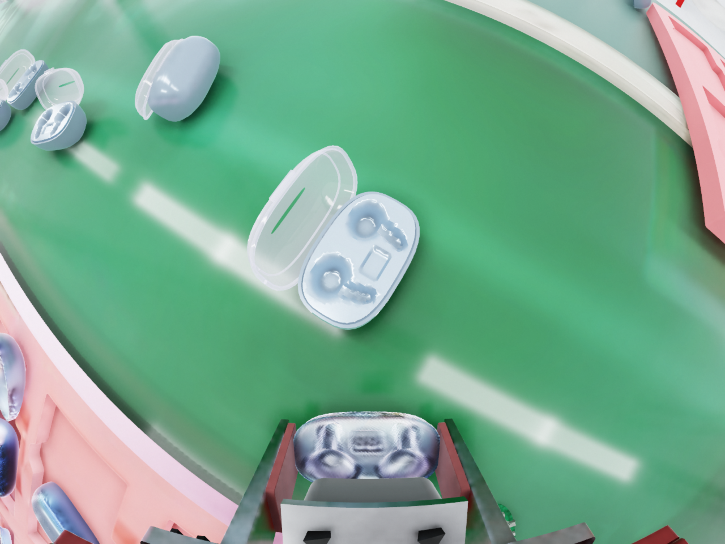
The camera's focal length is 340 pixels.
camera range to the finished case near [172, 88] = 16.7 centimeters
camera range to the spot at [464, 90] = 19.7 centimeters
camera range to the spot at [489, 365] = 15.9 centimeters
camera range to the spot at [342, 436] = 12.3 centimeters
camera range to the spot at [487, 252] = 17.2 centimeters
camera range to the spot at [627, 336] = 15.9 centimeters
